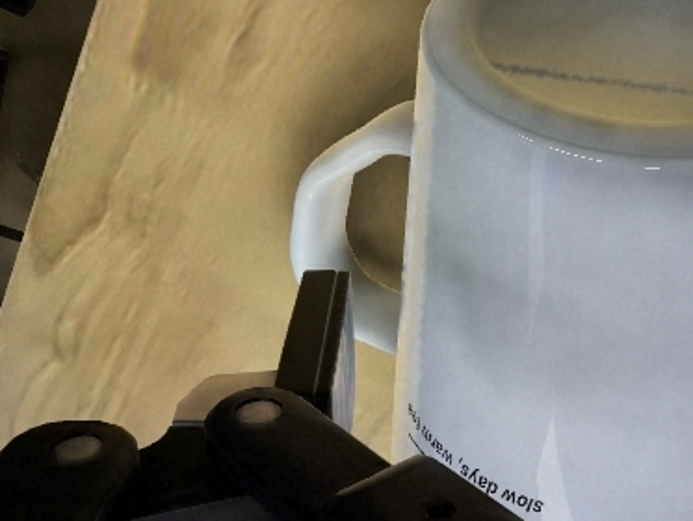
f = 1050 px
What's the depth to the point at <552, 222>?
Its depth is about 5.8 in.
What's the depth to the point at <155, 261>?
Its depth is about 11.8 in.
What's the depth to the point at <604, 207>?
Its depth is about 5.6 in.
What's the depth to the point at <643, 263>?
Its depth is about 5.8 in.
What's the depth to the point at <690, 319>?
Its depth is about 6.1 in.
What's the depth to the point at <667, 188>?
Its depth is about 5.5 in.
